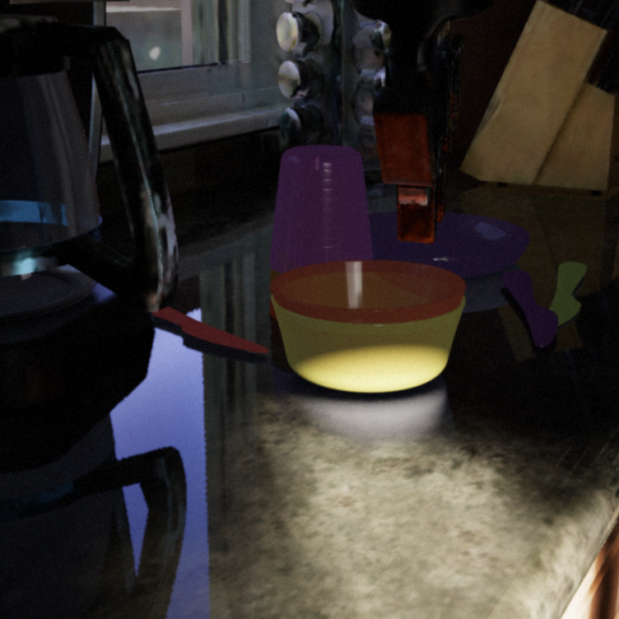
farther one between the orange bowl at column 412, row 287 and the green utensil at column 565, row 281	The green utensil.
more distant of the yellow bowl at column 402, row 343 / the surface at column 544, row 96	The surface at column 544, row 96.
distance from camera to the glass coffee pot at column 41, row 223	0.634 meters.
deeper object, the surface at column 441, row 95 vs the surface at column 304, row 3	The surface at column 304, row 3.
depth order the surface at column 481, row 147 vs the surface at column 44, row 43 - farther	The surface at column 481, row 147.
